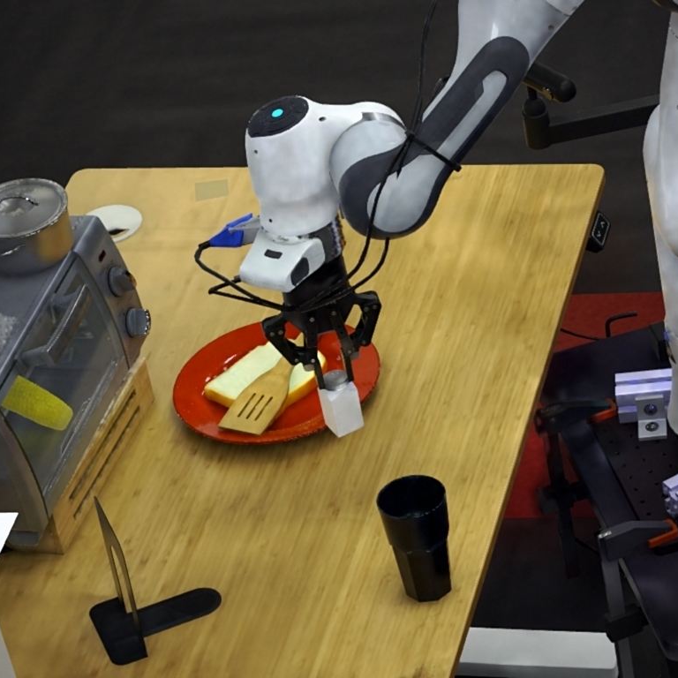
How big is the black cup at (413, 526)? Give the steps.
Real size ≈ 14.4 cm
Opposite edges: (408, 474), (422, 601)
Apparent size = √((422 − 408)² + (601 − 474)²) = 128 px
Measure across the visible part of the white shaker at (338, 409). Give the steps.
Real size ≈ 4.5 cm
Opposite edges: (323, 413), (360, 405)
Apparent size = √((360 − 323)² + (413 − 405)²) = 38 px
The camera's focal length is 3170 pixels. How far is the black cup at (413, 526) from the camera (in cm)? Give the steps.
Depth = focal length × real size ÷ apparent size = 3170 × 14.4 ÷ 128 = 356.6 cm
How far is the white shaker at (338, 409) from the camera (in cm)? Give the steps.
Depth = focal length × real size ÷ apparent size = 3170 × 4.5 ÷ 38 = 375.4 cm
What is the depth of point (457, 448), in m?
3.746
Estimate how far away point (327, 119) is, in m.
3.376
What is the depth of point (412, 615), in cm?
350.9
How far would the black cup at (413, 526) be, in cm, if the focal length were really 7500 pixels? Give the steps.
Depth = focal length × real size ÷ apparent size = 7500 × 14.4 ÷ 128 = 843.8 cm
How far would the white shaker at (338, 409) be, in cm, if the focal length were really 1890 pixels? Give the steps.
Depth = focal length × real size ÷ apparent size = 1890 × 4.5 ÷ 38 = 223.8 cm
